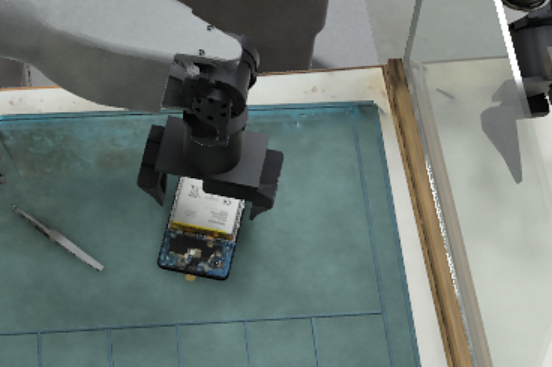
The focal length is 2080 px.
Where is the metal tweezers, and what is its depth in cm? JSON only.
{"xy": [80, 253], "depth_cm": 208.5}
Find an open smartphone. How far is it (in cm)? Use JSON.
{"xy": [179, 252], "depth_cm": 209.6}
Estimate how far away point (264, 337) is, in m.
2.064
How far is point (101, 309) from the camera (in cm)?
205.8
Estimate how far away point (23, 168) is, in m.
2.136
